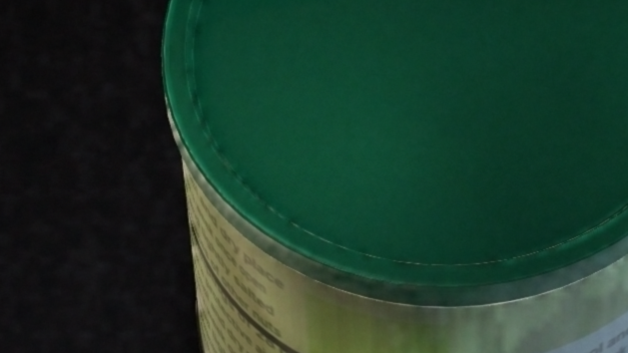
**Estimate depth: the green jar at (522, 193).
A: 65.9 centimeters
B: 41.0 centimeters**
A

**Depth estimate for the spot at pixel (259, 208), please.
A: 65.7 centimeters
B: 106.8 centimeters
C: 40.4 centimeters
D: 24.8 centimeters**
A

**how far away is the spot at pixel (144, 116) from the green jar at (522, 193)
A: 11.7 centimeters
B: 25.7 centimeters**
A

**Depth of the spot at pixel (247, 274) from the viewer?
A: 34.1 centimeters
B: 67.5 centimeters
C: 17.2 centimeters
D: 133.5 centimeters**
B

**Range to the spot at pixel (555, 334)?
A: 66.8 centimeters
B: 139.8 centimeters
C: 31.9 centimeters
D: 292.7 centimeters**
A

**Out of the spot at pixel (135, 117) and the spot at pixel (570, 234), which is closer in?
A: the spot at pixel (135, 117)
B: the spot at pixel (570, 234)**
B

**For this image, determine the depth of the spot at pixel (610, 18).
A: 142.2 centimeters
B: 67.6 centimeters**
B

